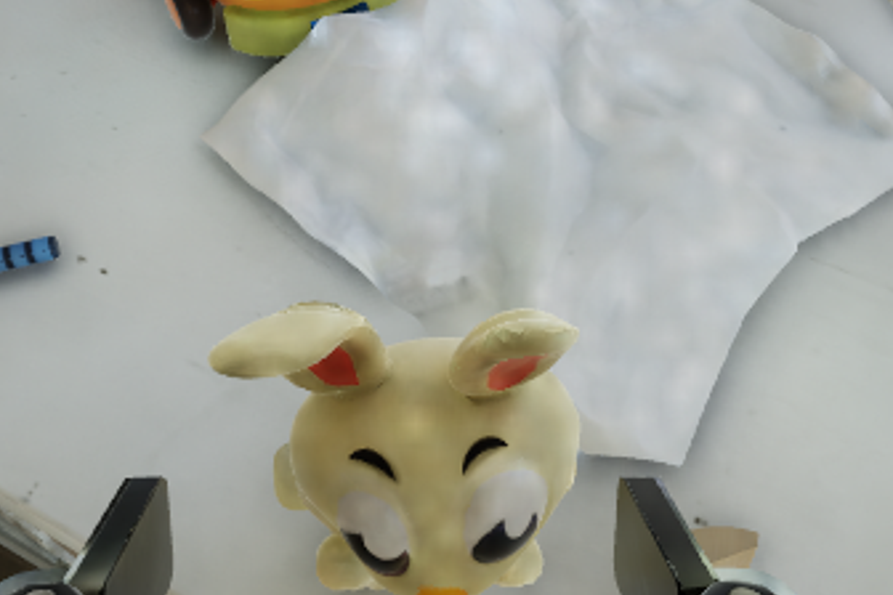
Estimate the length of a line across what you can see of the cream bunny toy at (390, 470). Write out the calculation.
Actual size ≈ 4.7 cm
Edge pixels: (386, 589), (395, 345)
Size in the image = √((395 - 386)² + (589 - 345)²) = 244 px
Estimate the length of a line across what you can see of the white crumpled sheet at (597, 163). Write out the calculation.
Actual size ≈ 15.6 cm
Edge pixels: (396, 1), (760, 295)
Size in the image = √((760 - 396)² + (295 - 1)²) = 468 px
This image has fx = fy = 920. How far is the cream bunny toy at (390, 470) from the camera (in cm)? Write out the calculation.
Depth = focal length × actual size / size in the image = 920 × 4.7 / 244 = 17.7 cm
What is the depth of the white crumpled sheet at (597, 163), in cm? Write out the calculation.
Depth = focal length × actual size / size in the image = 920 × 15.6 / 468 = 30.7 cm
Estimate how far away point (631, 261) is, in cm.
28.1
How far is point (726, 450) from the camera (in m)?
0.264
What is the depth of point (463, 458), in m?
0.164
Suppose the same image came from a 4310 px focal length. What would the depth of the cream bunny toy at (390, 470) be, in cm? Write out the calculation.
Depth = focal length × actual size / size in the image = 4310 × 4.7 / 244 = 83.0 cm
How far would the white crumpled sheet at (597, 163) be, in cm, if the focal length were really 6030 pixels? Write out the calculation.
Depth = focal length × actual size / size in the image = 6030 × 15.6 / 468 = 201.0 cm
